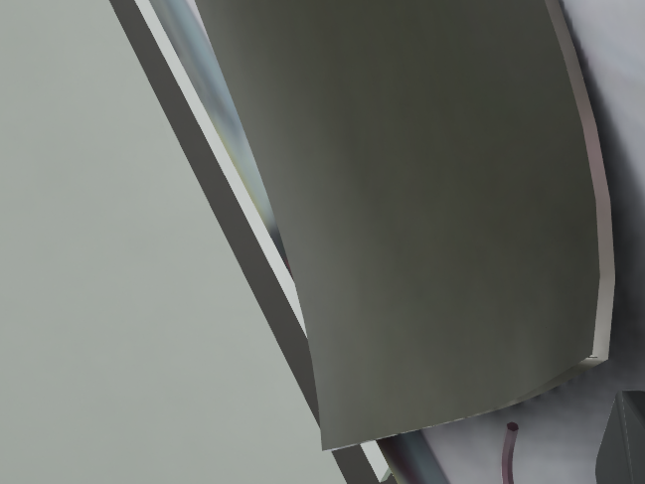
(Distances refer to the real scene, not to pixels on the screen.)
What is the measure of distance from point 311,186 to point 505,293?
7.9 centimetres

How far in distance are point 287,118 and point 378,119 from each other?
45 millimetres

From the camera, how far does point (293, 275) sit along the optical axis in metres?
0.27

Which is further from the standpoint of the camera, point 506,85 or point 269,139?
point 269,139

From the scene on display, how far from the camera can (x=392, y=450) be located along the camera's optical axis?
0.823 feet

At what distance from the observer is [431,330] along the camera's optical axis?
20.1cm

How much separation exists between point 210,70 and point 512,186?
0.464ft

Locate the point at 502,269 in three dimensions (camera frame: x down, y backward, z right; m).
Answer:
(0.004, -0.172, 0.027)

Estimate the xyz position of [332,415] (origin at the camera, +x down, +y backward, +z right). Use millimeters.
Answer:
(39, -252, 2)

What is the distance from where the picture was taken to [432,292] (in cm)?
19.8

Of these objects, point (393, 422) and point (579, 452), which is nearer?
point (579, 452)

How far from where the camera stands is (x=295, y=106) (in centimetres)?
23.9

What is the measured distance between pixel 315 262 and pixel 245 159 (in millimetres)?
46

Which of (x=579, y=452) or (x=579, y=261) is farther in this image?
(x=579, y=452)

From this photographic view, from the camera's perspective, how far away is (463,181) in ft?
0.59

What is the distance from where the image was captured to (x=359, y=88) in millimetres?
208

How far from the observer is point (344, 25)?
0.21 meters
